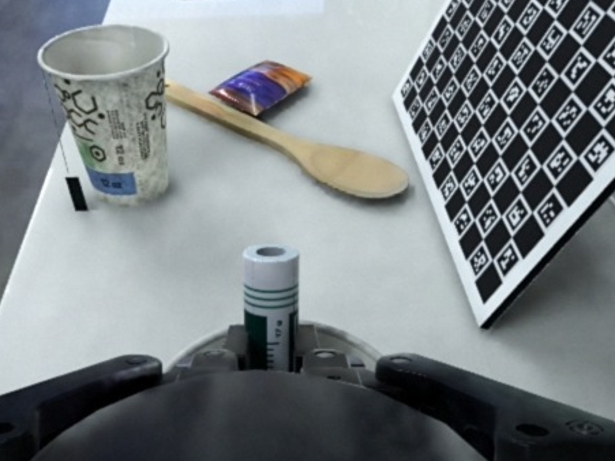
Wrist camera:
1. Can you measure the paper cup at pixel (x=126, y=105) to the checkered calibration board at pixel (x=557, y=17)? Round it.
Roughly 0.29m
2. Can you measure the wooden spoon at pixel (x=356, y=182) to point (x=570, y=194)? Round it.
Roughly 0.19m
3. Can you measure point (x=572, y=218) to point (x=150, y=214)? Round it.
Roughly 0.29m
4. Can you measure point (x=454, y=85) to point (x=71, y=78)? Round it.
Roughly 0.29m
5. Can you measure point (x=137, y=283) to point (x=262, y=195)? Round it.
Roughly 0.13m
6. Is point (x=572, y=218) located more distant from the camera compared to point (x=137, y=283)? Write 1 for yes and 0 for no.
0
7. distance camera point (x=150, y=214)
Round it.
Roughly 0.46m
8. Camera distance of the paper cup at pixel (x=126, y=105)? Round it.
Roughly 0.41m
